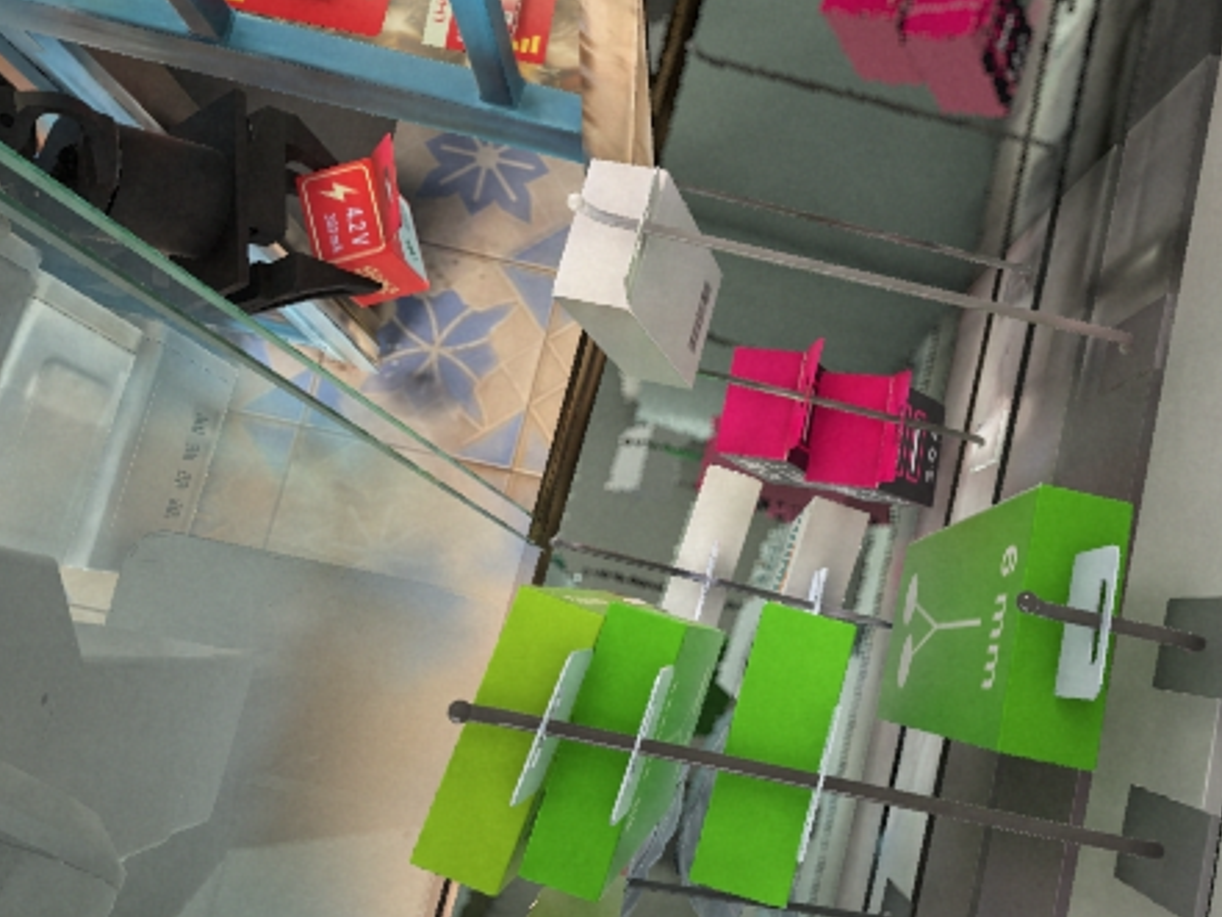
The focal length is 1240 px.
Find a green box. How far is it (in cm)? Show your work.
Location: (633, 685)
Opposite edges: (576, 894), (668, 615)
Span in the image = √((668 − 576)² + (894 − 615)²) = 294 px
True span ≈ 8.1 cm
Distance = focal length × true span / span in the image = 1240 × 8.1 / 294 = 34.2 cm
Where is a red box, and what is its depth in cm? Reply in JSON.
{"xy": [356, 225], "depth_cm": 66.5}
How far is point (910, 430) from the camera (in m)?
0.72
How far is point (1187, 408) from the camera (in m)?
0.43
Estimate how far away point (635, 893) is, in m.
0.66
